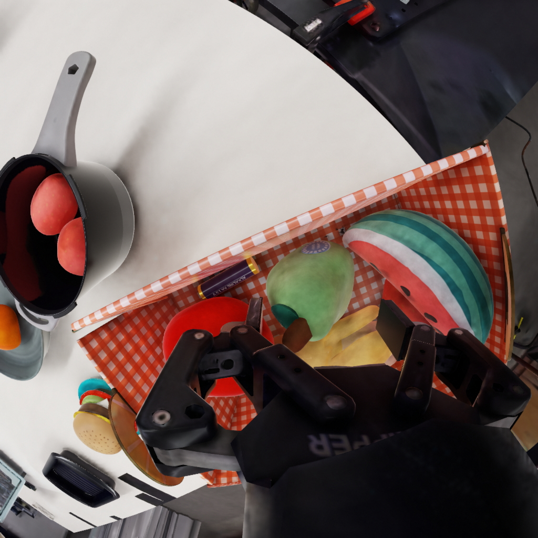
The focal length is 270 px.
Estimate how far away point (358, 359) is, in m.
0.177
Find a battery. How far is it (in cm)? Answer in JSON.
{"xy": [220, 280], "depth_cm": 20.6}
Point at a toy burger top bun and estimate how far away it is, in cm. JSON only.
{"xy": [90, 423], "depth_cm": 21.3}
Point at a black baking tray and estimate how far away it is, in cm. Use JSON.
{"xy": [62, 466], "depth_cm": 35.4}
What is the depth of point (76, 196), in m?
0.126
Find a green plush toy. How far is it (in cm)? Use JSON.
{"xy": [326, 285], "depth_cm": 14.7}
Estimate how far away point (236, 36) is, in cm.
16.5
